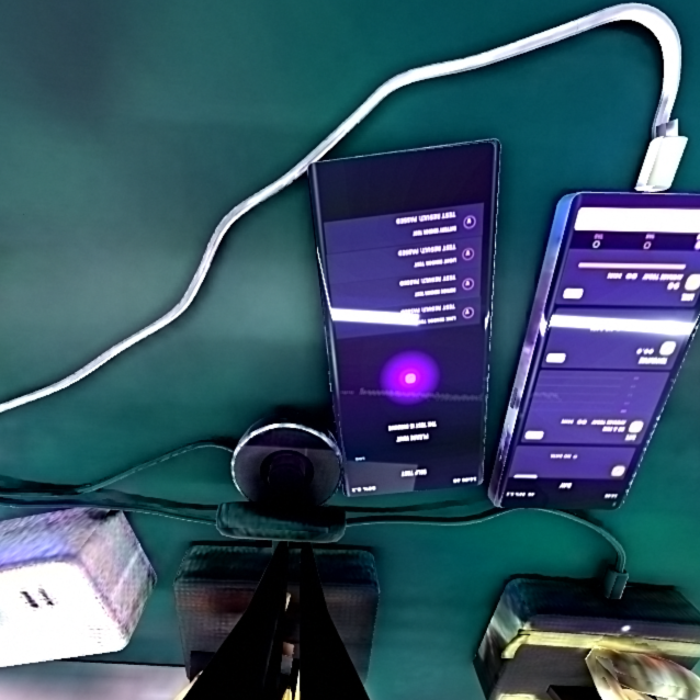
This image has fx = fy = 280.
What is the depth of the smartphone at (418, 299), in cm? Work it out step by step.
True size ≈ 15.9 cm
Edge pixels: (402, 150), (439, 489)
Apparent size = √((439 − 402)² + (489 − 150)²) = 341 px
Depth = focal length × true size ÷ apparent size = 280 × 15.9 ÷ 341 = 13.1 cm
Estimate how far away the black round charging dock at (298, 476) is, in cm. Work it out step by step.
True size ≈ 5.4 cm
Edge pixels: (231, 473), (342, 479)
Apparent size = √((342 − 231)² + (479 − 473)²) = 111 px
Depth = focal length × true size ÷ apparent size = 280 × 5.4 ÷ 111 = 13.6 cm
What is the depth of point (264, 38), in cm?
10.1
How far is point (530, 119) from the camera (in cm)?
10.7
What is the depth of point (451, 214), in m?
0.108
